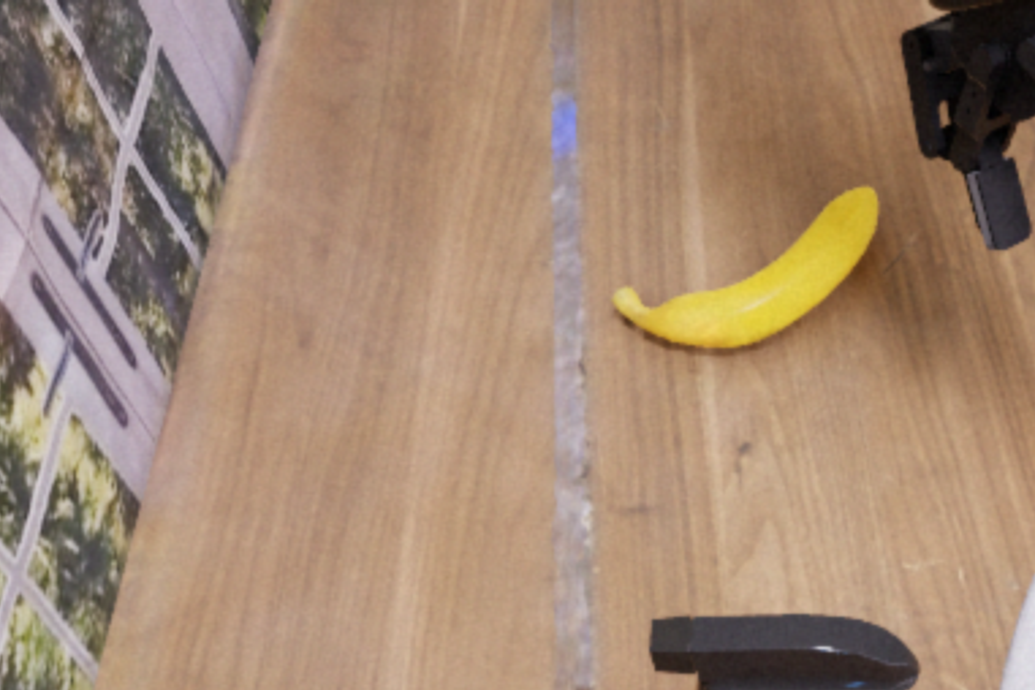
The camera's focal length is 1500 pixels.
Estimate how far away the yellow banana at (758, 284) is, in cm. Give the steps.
Actual span ≈ 14.1 cm
Opposite edges: (651, 331), (871, 236)
Span in the image = √((871 - 651)² + (331 - 236)²) = 240 px
Depth = focal length × actual span / span in the image = 1500 × 14.1 / 240 = 88.1 cm
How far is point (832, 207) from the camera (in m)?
0.883
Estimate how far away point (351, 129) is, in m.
1.116
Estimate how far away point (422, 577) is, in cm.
81.3
